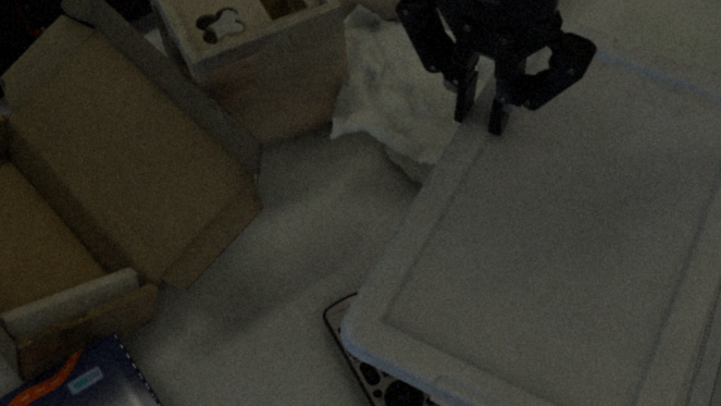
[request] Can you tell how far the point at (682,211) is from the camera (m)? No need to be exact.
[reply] 0.62 metres.
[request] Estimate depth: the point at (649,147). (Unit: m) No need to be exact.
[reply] 0.65 metres.
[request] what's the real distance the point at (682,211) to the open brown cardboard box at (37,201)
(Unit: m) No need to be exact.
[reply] 0.57 metres.
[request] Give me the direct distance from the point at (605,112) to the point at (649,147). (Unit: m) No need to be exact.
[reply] 0.04 metres.
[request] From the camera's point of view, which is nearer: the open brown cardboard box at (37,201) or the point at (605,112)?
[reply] The point at (605,112).
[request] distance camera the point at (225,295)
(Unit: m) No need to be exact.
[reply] 0.78 metres.
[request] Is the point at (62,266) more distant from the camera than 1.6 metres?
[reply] No.
